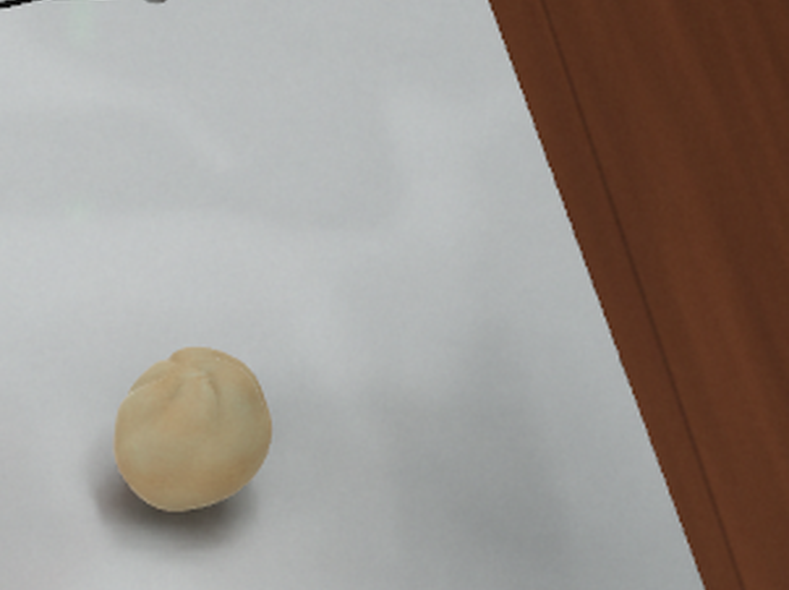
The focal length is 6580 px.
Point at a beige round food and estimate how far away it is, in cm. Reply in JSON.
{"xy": [223, 429], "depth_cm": 245.0}
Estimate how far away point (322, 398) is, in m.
2.532
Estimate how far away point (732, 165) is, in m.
3.816
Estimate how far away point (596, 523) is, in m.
2.489
